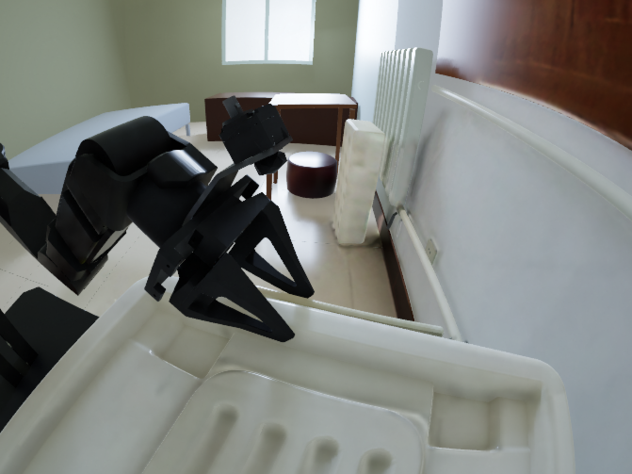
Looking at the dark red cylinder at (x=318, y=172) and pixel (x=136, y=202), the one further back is the dark red cylinder at (x=318, y=172).
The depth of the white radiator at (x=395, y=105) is 1.074 meters.
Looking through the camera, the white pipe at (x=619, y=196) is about 0.197 meters away.
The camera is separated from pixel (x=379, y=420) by 0.141 meters.
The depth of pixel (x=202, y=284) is 0.150 meters.
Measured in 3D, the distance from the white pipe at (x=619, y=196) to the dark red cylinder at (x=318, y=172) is 1.660 meters.
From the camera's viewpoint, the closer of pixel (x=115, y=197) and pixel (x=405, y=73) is pixel (x=115, y=197).
